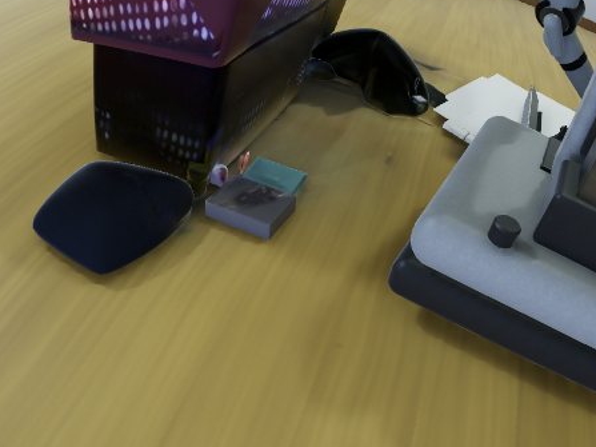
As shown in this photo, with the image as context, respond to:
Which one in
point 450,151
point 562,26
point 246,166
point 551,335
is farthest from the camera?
point 450,151

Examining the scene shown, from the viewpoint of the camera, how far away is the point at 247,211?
0.834 meters

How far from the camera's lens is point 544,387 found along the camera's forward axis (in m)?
0.657

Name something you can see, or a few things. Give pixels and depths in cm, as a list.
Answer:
- dark navy rounded diamond (147, 210): 75.7 cm
- grey box (256, 203): 85.3 cm

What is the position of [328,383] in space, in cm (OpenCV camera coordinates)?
(3.9, 22.0, 64.1)

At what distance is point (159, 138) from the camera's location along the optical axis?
879 mm

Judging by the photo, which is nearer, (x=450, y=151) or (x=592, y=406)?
(x=592, y=406)

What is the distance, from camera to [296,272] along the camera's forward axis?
0.790 m

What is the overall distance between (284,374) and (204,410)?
0.123 metres

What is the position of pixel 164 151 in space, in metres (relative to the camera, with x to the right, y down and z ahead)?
(-0.255, -0.135, 0.893)

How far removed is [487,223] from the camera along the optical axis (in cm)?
62.9

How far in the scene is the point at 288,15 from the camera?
0.881 meters

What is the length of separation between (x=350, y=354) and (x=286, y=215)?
29.1 cm

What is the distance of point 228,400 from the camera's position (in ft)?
1.980

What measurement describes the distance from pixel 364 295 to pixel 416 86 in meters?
0.755

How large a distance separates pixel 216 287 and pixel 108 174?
27.1 cm

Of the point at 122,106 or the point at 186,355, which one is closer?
the point at 186,355

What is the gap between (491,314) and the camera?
0.630m
